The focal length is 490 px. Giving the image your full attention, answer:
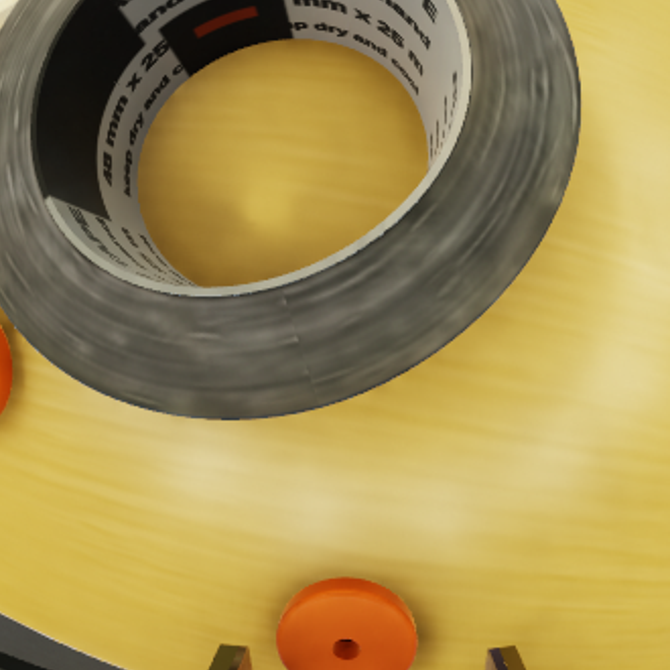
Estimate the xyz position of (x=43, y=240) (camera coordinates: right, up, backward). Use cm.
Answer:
(-5.2, 1.7, -7.5)

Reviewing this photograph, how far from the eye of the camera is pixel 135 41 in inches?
3.75

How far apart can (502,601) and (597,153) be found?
128mm

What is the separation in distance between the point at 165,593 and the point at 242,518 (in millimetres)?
37

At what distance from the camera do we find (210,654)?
4.85 inches

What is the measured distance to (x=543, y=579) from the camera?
11.7 centimetres

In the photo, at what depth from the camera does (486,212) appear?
0.231 feet

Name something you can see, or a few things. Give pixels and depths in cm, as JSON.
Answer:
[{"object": "orange disc", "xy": [301, 620], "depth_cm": 11.1}]

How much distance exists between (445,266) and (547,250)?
0.06 metres

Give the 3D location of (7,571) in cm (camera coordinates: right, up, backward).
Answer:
(-11.3, -7.9, -12.8)

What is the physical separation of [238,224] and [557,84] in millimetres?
82

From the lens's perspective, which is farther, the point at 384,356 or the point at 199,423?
the point at 199,423

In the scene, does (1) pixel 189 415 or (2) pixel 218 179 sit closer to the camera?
(1) pixel 189 415

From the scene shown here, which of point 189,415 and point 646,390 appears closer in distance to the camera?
point 189,415

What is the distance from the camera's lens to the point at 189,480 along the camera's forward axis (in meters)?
0.12

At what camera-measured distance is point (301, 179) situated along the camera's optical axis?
4.73 inches

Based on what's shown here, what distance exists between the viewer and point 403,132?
0.12m

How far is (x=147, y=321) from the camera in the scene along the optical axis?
0.07 meters
